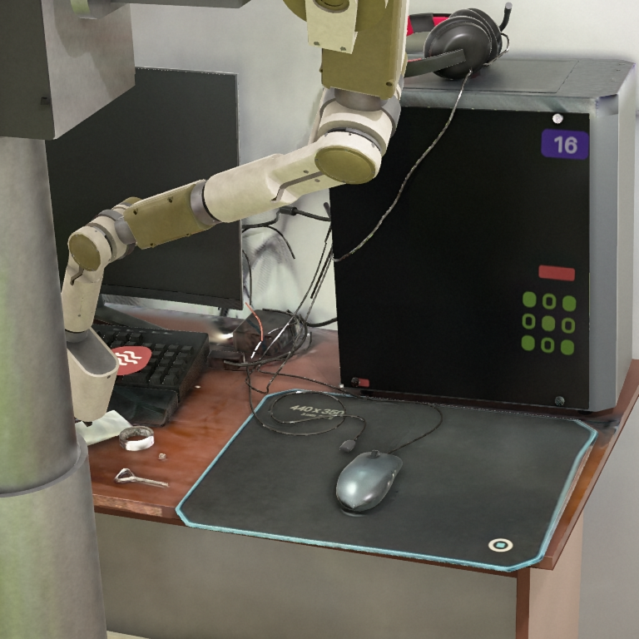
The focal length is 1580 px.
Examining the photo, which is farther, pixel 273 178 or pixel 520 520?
pixel 520 520

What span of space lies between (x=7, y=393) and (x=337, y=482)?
0.52m

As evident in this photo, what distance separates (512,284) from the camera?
197.2 cm

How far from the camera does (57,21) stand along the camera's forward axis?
1.29 meters

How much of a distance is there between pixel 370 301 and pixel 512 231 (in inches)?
8.53

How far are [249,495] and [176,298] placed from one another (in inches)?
16.79

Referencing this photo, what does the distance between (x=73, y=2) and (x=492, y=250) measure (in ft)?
2.74

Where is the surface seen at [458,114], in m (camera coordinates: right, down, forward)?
(0.168, -0.248, 1.907)

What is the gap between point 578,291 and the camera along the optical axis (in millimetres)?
1947

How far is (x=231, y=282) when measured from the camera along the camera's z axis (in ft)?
7.19

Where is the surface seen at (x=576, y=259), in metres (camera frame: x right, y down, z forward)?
(0.314, -0.074, 1.931)

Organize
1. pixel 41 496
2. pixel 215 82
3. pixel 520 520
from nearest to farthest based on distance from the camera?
pixel 41 496 < pixel 520 520 < pixel 215 82

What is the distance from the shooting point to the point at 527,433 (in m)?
1.99

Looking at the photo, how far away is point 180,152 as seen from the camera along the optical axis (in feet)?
7.08

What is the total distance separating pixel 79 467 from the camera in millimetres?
1549

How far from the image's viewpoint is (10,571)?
153.6 cm

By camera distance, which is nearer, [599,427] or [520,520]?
[520,520]
